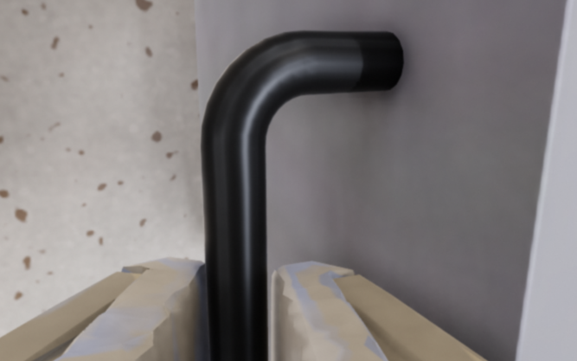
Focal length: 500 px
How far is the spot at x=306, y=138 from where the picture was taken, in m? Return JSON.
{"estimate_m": 0.103}
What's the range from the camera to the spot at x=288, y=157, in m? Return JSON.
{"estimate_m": 0.112}
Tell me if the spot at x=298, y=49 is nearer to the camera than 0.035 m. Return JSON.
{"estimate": false}
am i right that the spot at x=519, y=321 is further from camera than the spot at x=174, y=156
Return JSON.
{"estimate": false}
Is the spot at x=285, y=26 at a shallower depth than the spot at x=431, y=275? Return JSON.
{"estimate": false}
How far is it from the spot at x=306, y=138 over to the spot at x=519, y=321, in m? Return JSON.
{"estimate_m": 0.055}
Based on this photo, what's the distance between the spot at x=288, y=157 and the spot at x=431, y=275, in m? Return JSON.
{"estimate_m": 0.048}
